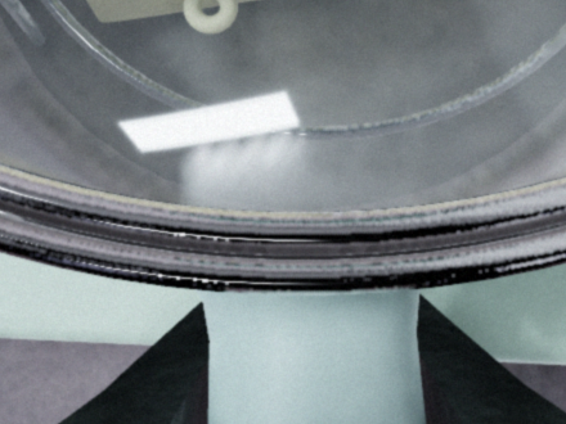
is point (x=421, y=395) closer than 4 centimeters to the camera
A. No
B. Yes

A

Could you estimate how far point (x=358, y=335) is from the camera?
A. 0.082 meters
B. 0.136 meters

A

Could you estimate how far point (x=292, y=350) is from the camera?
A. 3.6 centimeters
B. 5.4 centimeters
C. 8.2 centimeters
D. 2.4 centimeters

C

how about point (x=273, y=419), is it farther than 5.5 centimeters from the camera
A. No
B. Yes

B

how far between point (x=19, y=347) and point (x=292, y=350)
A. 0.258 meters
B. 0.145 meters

B

